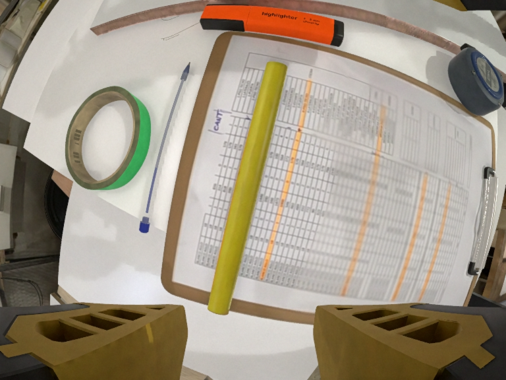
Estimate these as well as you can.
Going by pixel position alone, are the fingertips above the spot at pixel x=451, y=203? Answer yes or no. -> no
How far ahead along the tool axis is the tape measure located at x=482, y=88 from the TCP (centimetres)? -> 5.1 centimetres
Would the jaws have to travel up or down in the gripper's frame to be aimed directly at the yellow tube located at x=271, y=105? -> up
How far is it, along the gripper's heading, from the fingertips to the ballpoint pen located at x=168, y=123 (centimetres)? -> 9.4 centimetres
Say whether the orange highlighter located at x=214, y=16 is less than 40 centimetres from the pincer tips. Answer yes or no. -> yes
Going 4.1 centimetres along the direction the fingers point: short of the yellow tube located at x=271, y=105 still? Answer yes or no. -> yes
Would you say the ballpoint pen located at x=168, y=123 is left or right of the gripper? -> left
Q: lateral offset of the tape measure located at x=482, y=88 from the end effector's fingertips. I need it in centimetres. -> right: 21.4 centimetres
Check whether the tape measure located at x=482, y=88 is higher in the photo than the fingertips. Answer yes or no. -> yes
